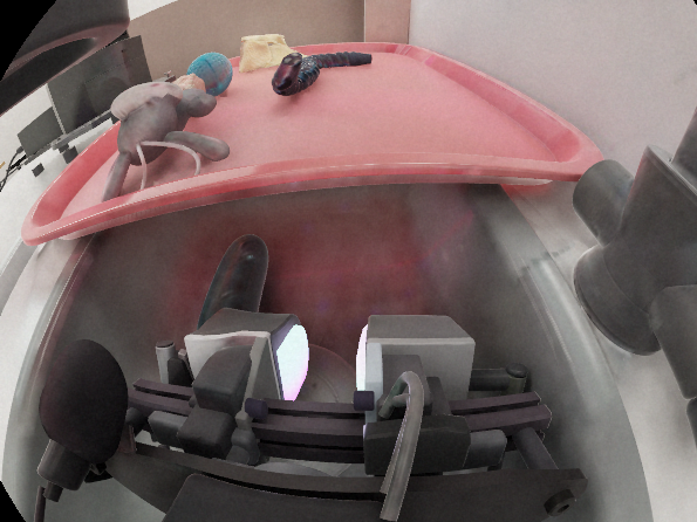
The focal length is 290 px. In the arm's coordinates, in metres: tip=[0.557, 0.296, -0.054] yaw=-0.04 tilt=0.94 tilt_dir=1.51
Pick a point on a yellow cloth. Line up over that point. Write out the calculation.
Yellow cloth: pixel (267, 56)
Spot straight below the gripper: (342, 363)
Error right in the image ≈ -0.112 m
Error up in the image ≈ 0.313 m
Image right, in the arm's axes = (cos(yaw), sin(yaw)) = (cos(-0.04), sin(-0.04)) = (0.999, -0.040)
Image up, in the arm's axes = (-sin(yaw), cos(yaw)) = (0.040, 0.999)
Move = error right × image right + error up × image up = -0.112 × (0.999, -0.040) + 0.313 × (0.040, 0.999) = (-0.099, 0.317) m
Goal = tip + move = (0.557, 0.296) + (-0.099, 0.317) = (0.458, 0.613) m
Length of the move = √((-0.099)² + 0.317²) = 0.332 m
Already lined up (within 0.02 m)? 0.332 ≥ 0.02, so no
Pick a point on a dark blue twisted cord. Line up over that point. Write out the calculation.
Dark blue twisted cord: pixel (294, 67)
Spot straight below the gripper: (342, 363)
Error right in the image ≈ -0.030 m
Error up in the image ≈ 0.113 m
Image right, in the arm's axes = (cos(yaw), sin(yaw)) = (cos(-0.04), sin(-0.04)) = (0.999, -0.040)
Image up, in the arm's axes = (-sin(yaw), cos(yaw)) = (0.040, 0.999)
Move = error right × image right + error up × image up = -0.030 × (0.999, -0.040) + 0.113 × (0.040, 0.999) = (-0.025, 0.114) m
Goal = tip + move = (0.557, 0.296) + (-0.025, 0.114) = (0.532, 0.410) m
Length of the move = √((-0.025)² + 0.114²) = 0.117 m
Already lined up (within 0.02 m)? 0.117 ≥ 0.02, so no
